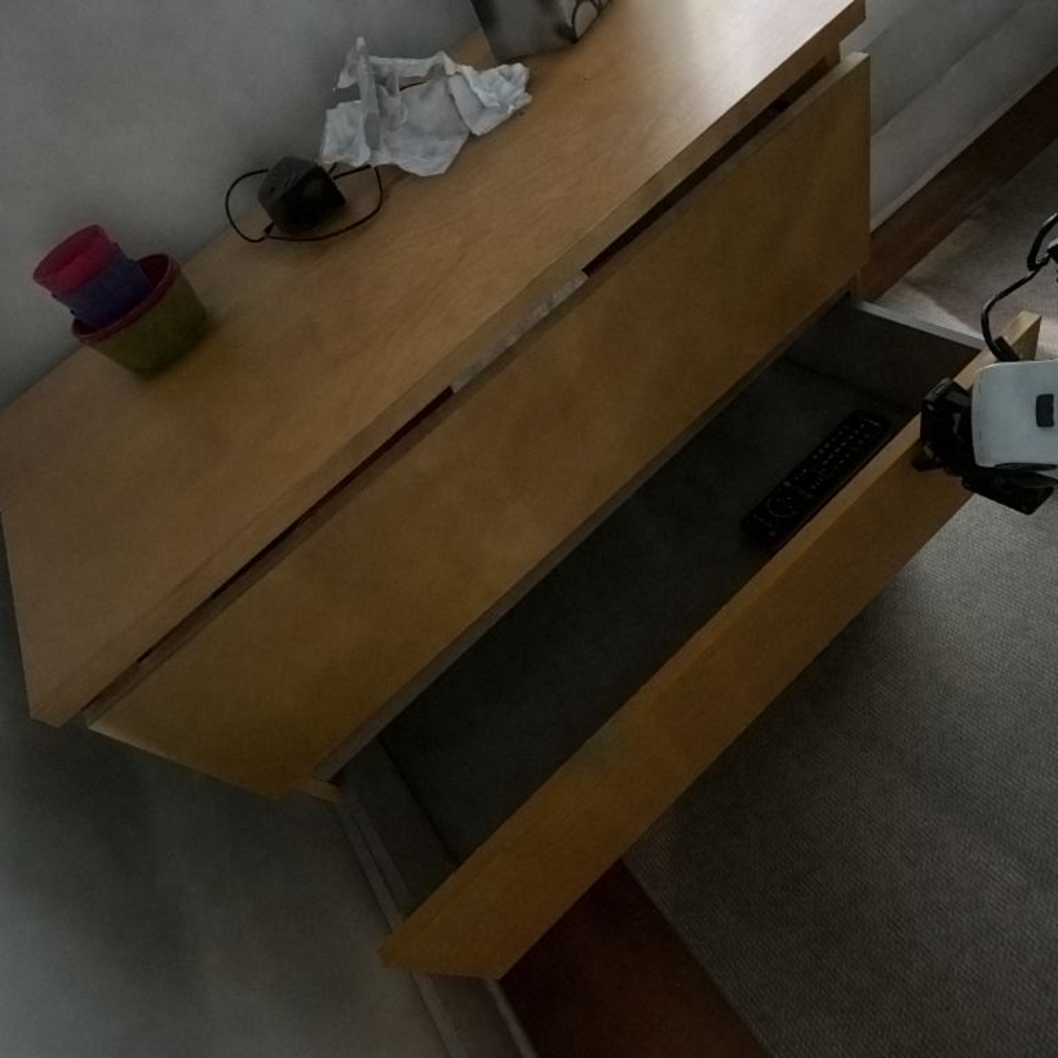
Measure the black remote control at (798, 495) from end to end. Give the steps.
Physical span ≈ 21.8 cm
Endpoints: (753, 541), (880, 414)
Span in the image = √((880 - 753)² + (541 - 414)²) = 180 px
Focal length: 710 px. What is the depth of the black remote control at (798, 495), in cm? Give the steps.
Distance from the camera = focal length · physical span / span in the image = 710 · 21.8 / 180 = 86.0 cm
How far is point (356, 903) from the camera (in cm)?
85.9
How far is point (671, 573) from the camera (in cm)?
85.3
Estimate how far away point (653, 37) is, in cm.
65.7
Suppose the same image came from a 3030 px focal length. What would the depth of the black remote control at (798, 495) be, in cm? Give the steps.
Distance from the camera = focal length · physical span / span in the image = 3030 · 21.8 / 180 = 367.0 cm
